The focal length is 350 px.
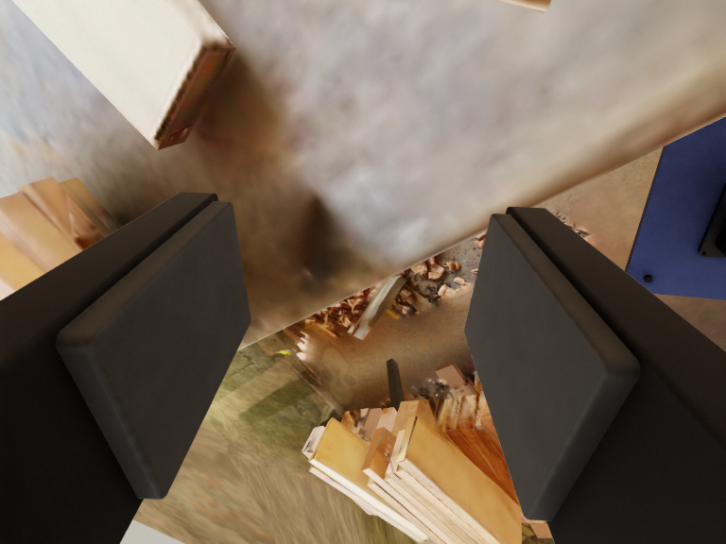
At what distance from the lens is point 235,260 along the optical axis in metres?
0.06

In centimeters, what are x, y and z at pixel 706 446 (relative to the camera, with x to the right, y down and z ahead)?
(2.4, 1.2, 2.4)

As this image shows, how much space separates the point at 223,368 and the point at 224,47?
0.576ft

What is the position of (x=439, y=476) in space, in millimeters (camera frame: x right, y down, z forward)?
(113, 305, 528)

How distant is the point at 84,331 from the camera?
0.104 feet

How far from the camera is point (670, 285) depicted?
0.80m

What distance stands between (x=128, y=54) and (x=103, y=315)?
0.21m

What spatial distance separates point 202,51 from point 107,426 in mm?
182

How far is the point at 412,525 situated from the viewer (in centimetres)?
60.6

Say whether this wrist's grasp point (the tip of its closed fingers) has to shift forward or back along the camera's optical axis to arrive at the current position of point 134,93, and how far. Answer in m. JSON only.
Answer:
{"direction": "forward", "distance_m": 0.122}

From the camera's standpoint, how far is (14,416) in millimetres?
28

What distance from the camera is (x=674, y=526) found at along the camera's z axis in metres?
0.03

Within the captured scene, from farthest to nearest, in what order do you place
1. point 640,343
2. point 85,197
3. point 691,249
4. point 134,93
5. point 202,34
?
1. point 691,249
2. point 85,197
3. point 134,93
4. point 202,34
5. point 640,343

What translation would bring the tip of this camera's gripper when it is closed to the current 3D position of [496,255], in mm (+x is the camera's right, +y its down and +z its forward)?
(22, -3, -11)

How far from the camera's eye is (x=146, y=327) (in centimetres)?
3.9

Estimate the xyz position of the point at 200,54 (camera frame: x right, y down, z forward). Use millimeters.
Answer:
(-76, -102, 167)

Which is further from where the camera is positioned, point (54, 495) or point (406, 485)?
point (406, 485)

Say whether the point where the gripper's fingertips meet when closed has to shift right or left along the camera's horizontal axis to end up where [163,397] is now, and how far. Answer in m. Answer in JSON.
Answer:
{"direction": "left", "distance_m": 0.023}

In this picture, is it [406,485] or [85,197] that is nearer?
[85,197]

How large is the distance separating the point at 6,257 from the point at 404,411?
0.58 metres

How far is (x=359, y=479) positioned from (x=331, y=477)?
0.161ft

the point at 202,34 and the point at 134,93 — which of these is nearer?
the point at 202,34

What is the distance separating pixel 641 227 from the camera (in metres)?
0.76

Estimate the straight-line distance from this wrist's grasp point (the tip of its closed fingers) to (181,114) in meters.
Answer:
0.18

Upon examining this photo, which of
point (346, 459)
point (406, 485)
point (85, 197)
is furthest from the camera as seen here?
point (346, 459)

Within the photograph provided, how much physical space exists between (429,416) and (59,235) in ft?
1.83

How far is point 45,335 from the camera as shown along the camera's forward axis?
30 millimetres
